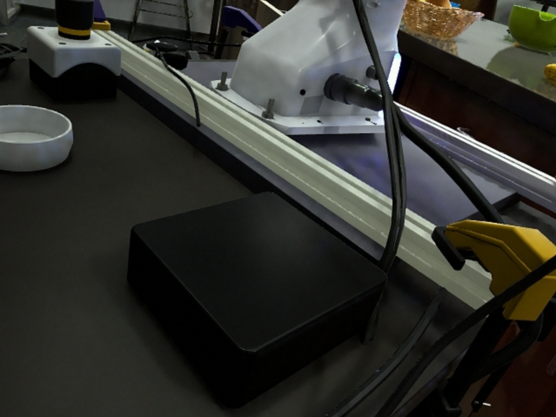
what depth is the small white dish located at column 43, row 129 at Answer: 16.0 in
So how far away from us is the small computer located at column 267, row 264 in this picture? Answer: 10.3 in
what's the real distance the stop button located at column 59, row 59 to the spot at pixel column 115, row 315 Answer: 12.6 in
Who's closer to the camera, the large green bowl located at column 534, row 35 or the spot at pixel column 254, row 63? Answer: The spot at pixel column 254, row 63
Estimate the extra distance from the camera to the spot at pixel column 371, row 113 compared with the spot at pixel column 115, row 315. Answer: 10.8 in
